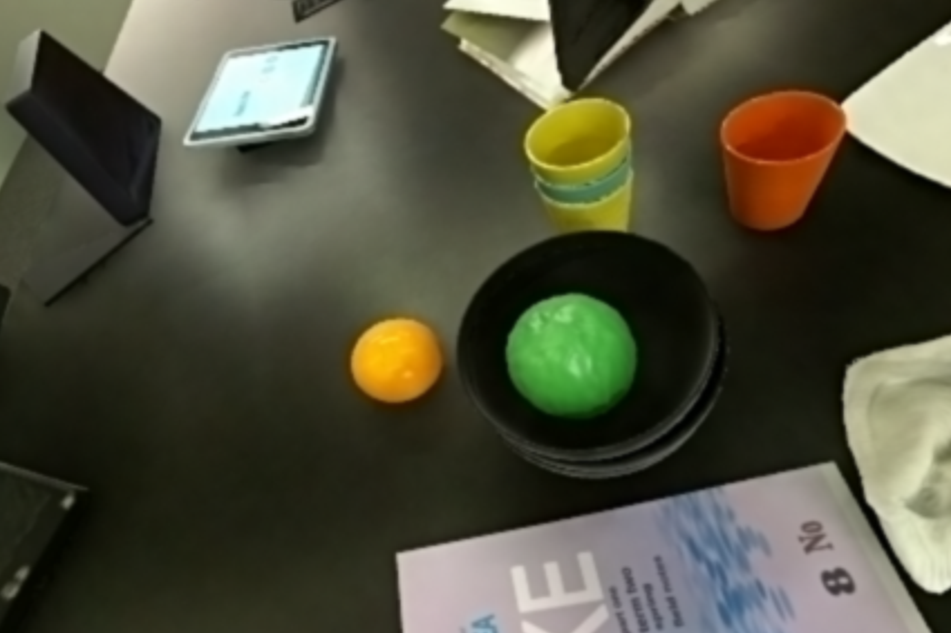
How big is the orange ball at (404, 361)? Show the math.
Physical span ≈ 7.5 cm
Endpoints: (351, 361), (442, 361)
Span in the image = 442 − 351 = 91 px
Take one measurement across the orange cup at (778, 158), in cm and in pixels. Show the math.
Physical span ≈ 7.9 cm
Endpoints: (720, 129), (820, 179)
Span in the image = √((820 − 720)² + (179 − 129)²) = 112 px
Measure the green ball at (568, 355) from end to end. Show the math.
Physical span ≈ 7.8 cm
Endpoints: (505, 355), (634, 355)
Span in the image = 634 − 505 = 129 px
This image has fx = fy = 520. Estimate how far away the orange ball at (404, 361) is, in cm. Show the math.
Depth = focal length × physical span / span in the image = 520 × 7.5 / 91 = 42.9 cm
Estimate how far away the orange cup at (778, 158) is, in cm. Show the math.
Depth = focal length × physical span / span in the image = 520 × 7.9 / 112 = 36.7 cm
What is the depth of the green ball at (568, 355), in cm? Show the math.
Depth = focal length × physical span / span in the image = 520 × 7.8 / 129 = 31.4 cm
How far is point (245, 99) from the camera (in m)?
0.790
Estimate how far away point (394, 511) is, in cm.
40.8
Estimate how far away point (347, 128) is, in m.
0.749
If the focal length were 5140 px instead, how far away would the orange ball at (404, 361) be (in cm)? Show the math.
Depth = focal length × physical span / span in the image = 5140 × 7.5 / 91 = 423.6 cm
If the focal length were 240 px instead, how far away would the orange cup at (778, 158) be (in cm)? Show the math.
Depth = focal length × physical span / span in the image = 240 × 7.9 / 112 = 16.9 cm
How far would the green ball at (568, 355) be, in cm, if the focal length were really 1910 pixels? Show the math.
Depth = focal length × physical span / span in the image = 1910 × 7.8 / 129 = 115.5 cm
